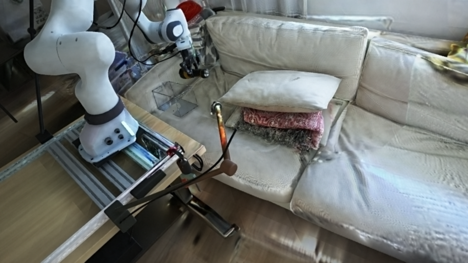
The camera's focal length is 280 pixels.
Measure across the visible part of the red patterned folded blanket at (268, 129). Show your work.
Actual span ≈ 46.2 cm
Opposite edges: (233, 128), (323, 133)
Span in the image = √((323 − 233)² + (133 − 128)²) = 90 px
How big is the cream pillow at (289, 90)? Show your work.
Actual span ≈ 52.5 cm
Opposite edges: (231, 87), (334, 94)
Span in the image = √((334 − 231)² + (94 − 87)²) = 103 px
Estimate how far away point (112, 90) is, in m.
0.917
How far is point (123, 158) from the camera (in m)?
1.004
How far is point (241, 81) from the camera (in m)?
1.519
